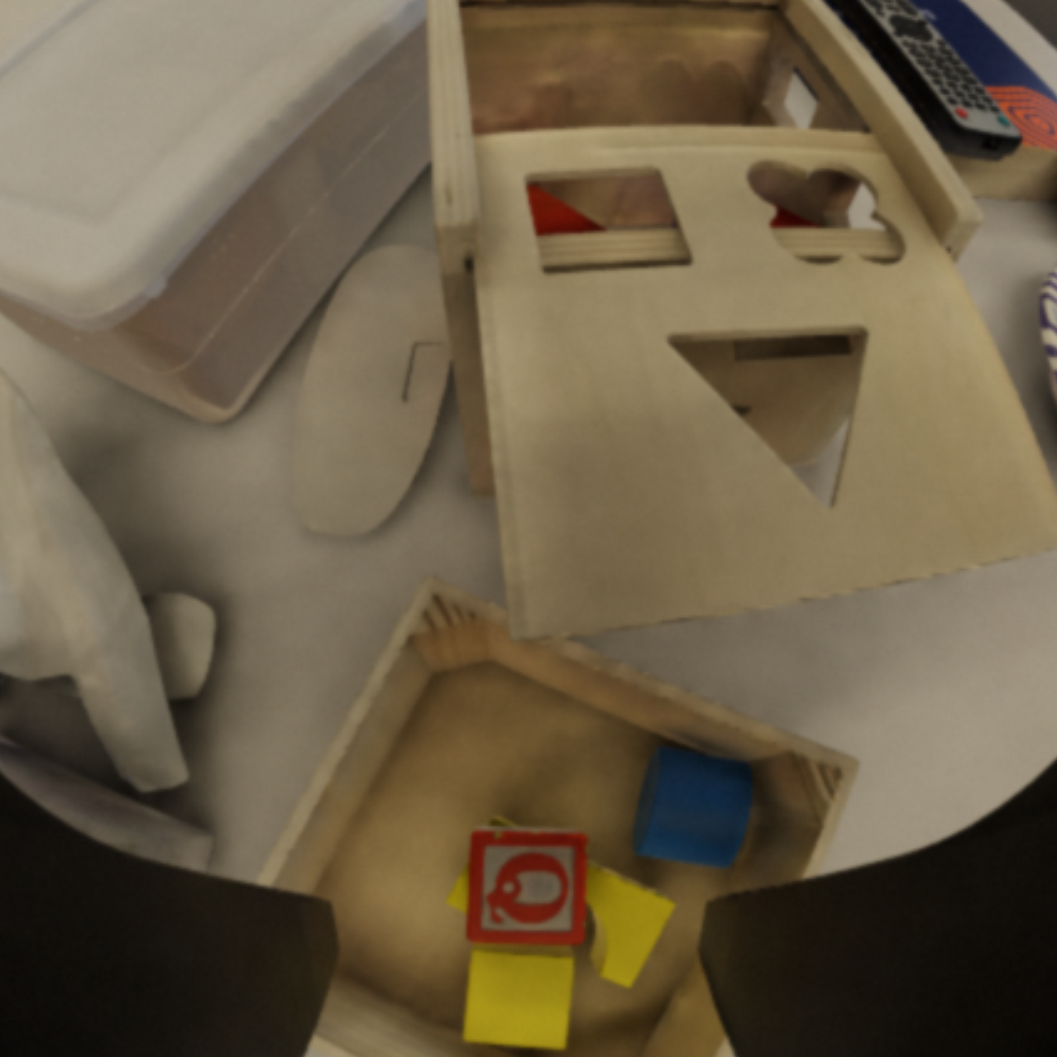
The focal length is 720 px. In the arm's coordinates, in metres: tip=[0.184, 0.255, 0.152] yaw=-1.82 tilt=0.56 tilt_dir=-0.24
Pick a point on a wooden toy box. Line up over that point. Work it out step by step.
Wooden toy box: pixel (631, 85)
Spot straight below the gripper: (518, 881)
Offset right in the picture ~ 0.045 m
Offset up in the picture ~ 0.268 m
Picture right, in the arm's axes = (cos(yaw), sin(yaw)) = (cos(-1.82), sin(-1.82)) = (-0.247, -0.969)
Picture up, in the arm's axes = (-sin(yaw), cos(yaw)) = (0.969, -0.247)
Move = offset right * picture right + offset up * picture up = 0.045 * (-0.247, -0.969) + 0.268 * (0.969, -0.247) = (0.249, -0.110) m
New position = tip + move = (0.184, 0.255) + (0.249, -0.110) = (0.433, 0.145) m
Distance to move = sqrt(0.249**2 + (-0.110)**2) = 0.272 m
Lined up before the move (within 0.02 m)? 0.272 >= 0.02, so no
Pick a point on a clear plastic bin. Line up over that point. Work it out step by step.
Clear plastic bin: pixel (224, 289)
Spot straight below the gripper: (518, 881)
Offset right in the picture ~ -0.100 m
Offset up in the picture ~ 0.178 m
Picture right, in the arm's axes = (cos(yaw), sin(yaw)) = (cos(-1.82), sin(-1.82)) = (-0.247, -0.969)
Picture up, in the arm's axes = (-sin(yaw), cos(yaw)) = (0.969, -0.247)
Move = offset right * picture right + offset up * picture up = -0.100 * (-0.247, -0.969) + 0.178 * (0.969, -0.247) = (0.197, 0.053) m
New position = tip + move = (0.184, 0.255) + (0.197, 0.053) = (0.381, 0.308) m
Distance to move = sqrt(0.197**2 + 0.053**2) = 0.204 m
Lined up before the move (within 0.02 m)? 0.204 >= 0.02, so no
